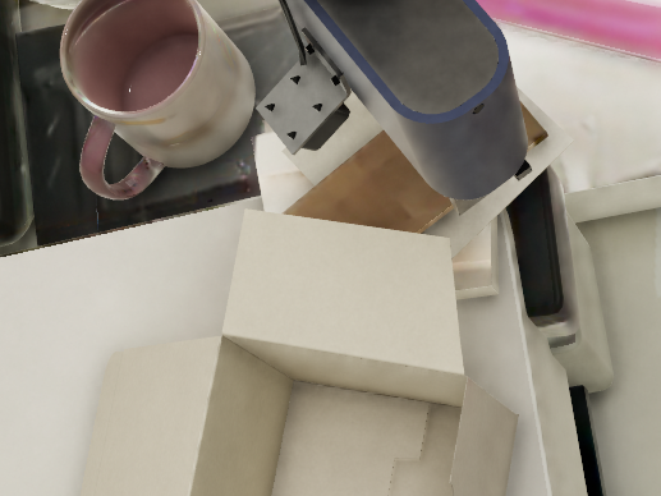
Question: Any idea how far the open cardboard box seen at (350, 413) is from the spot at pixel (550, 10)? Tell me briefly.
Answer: Roughly 27.8 centimetres in a straight line.

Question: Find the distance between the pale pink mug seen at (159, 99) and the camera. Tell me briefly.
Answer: Depth: 112.3 centimetres.

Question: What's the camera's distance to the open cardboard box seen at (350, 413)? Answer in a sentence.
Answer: The open cardboard box seen at (350, 413) sits about 91.6 centimetres away.

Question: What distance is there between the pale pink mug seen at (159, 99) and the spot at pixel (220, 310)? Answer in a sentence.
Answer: They're about 21.0 centimetres apart.

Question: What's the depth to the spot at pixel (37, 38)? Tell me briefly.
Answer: Estimated at 116.7 centimetres.

